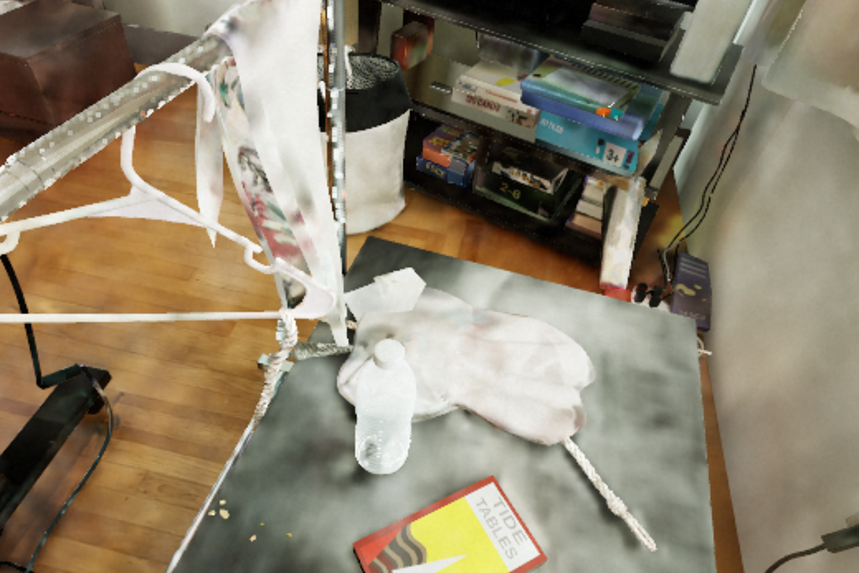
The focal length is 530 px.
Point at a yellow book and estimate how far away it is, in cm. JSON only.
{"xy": [456, 567], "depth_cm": 54.4}
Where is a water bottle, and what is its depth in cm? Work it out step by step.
Position in the image: (387, 400)
Opposite edges: (357, 415), (412, 415)
Size in pixels = 412 - 357 = 55 px
Physical size ≈ 5.7 cm
Depth = focal length × physical size / size in pixels = 530 × 5.7 / 55 = 54.9 cm
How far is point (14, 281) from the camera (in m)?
0.748
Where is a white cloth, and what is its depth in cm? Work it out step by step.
Position in the image: (469, 350)
Opposite edges: (355, 328), (579, 394)
Size in pixels = √((579 - 355)² + (394 - 328)²) = 234 px
Physical size ≈ 31.8 cm
Depth = focal length × physical size / size in pixels = 530 × 31.8 / 234 = 72.0 cm
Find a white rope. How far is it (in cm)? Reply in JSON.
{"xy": [306, 354], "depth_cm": 71.7}
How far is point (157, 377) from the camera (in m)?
1.218
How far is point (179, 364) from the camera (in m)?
1.248
